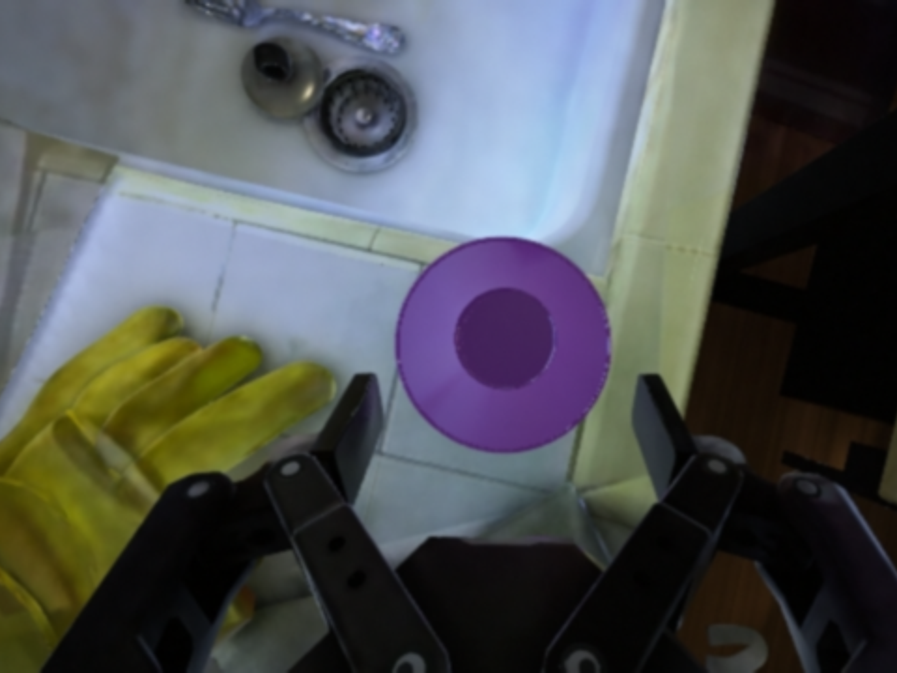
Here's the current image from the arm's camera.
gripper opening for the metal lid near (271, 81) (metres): 0.07
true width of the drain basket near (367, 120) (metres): 0.08
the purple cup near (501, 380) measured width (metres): 0.08
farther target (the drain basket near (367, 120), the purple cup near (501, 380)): drain basket
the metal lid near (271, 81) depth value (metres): 0.42
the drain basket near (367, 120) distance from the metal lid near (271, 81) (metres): 0.09
